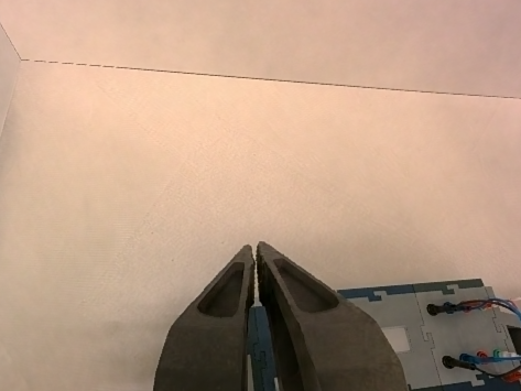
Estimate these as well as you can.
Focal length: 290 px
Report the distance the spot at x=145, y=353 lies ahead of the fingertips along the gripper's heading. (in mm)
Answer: ~112 mm
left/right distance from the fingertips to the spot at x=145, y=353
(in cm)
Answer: left 11.8 cm
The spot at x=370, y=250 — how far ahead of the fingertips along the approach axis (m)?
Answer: ~0.254 m
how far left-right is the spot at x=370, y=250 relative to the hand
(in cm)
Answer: right 21.1 cm
